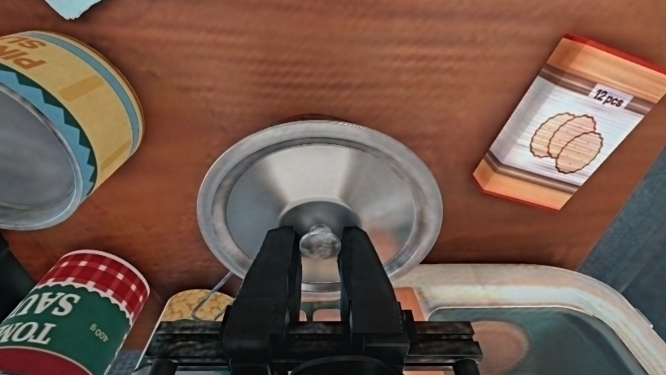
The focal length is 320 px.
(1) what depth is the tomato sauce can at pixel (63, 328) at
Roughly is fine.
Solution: 7 inches
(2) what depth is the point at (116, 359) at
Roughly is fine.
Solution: 11 inches
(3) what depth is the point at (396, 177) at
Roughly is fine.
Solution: 5 inches
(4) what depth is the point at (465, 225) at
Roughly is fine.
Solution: 8 inches
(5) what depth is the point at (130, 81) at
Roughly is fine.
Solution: 6 inches
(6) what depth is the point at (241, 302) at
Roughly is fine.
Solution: 4 inches
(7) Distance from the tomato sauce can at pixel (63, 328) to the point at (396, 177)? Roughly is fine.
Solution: 8 inches
